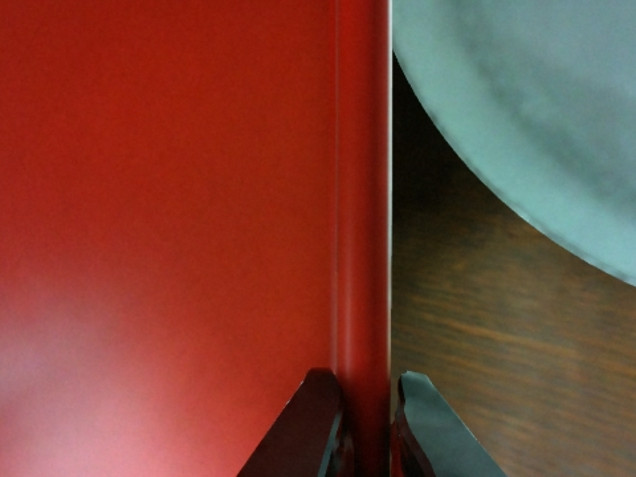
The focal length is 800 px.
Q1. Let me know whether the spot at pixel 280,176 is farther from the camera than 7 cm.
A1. Yes.

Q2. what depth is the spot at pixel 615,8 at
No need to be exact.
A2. ~15 cm.

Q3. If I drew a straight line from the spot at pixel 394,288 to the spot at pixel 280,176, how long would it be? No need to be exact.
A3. ~9 cm.

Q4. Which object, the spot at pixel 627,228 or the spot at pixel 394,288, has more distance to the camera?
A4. The spot at pixel 394,288.

